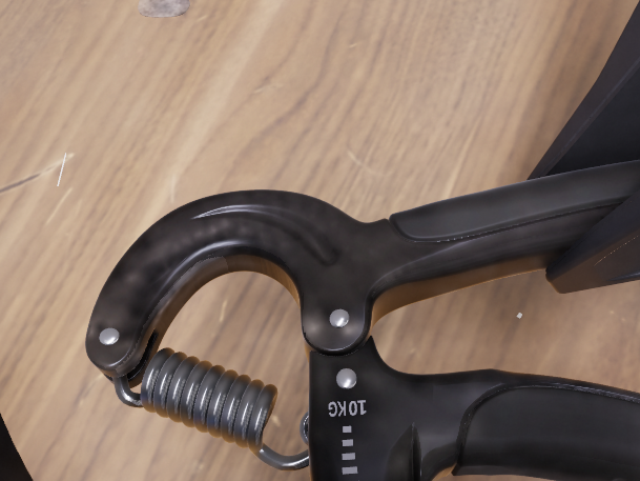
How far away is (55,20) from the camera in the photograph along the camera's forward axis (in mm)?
364

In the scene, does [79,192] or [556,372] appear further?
[79,192]

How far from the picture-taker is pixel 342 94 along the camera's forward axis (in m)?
0.34

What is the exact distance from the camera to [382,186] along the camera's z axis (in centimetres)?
31.2

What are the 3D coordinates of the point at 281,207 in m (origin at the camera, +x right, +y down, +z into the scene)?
(-0.009, -0.007, 0.175)

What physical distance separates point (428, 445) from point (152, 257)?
0.236ft

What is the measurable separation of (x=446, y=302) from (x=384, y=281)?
128 millimetres

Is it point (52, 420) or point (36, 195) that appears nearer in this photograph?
point (52, 420)

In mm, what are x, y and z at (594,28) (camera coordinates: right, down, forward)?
(123, -94, 345)

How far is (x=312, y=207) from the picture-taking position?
0.571 ft

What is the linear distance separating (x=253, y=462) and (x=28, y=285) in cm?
11.4

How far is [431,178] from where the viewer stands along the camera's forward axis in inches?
12.31

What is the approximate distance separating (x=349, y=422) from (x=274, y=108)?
8.11 inches

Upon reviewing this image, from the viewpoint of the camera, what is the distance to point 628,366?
272 millimetres

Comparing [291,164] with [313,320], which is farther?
[291,164]

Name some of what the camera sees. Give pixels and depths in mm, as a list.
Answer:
- black hand grip trainer (409, 259): 166 mm

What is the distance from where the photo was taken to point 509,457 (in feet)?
0.49

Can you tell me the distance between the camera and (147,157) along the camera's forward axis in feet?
1.06
